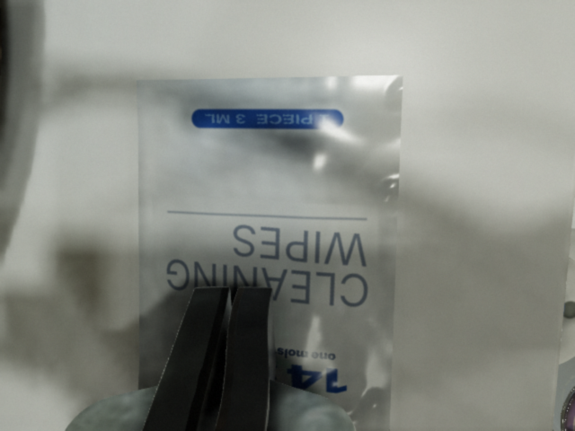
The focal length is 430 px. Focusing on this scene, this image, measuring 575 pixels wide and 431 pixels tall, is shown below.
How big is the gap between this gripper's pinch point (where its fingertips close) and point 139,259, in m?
0.027

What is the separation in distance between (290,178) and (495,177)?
0.130ft

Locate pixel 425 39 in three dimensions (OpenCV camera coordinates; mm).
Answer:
(26, -34, 83)

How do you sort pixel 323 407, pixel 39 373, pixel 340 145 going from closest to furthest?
pixel 323 407
pixel 340 145
pixel 39 373

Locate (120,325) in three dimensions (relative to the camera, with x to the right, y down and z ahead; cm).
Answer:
(-4.0, 2.7, 10.4)

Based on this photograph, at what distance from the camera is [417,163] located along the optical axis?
8.6cm

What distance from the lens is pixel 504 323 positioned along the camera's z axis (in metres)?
0.086

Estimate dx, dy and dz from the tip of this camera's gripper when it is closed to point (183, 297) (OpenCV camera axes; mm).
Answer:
(-13, -4, 7)

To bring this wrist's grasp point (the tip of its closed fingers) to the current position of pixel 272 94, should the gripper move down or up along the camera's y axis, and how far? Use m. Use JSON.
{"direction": "up", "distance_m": 0.047}

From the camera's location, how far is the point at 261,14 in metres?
0.088

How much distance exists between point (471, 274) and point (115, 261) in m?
0.079

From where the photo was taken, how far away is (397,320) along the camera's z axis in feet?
0.298

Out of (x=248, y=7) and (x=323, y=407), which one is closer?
(x=323, y=407)

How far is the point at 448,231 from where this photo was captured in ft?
0.283

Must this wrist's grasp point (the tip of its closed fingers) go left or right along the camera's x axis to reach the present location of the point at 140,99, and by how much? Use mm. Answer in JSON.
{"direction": "left", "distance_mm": 21}

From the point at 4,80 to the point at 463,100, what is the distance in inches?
4.04

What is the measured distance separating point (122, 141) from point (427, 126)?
66mm

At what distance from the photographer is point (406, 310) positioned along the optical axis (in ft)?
0.296

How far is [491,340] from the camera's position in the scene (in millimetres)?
87

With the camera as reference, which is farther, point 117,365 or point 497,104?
point 117,365

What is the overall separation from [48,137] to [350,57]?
7.2 centimetres

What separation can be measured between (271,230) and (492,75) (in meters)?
0.052

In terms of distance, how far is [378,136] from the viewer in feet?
0.281

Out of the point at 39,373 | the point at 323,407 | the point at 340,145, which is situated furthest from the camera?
the point at 39,373

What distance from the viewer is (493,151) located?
83mm

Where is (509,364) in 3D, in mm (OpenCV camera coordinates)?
(45, 30, 87)

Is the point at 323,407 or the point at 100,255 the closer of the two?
the point at 323,407
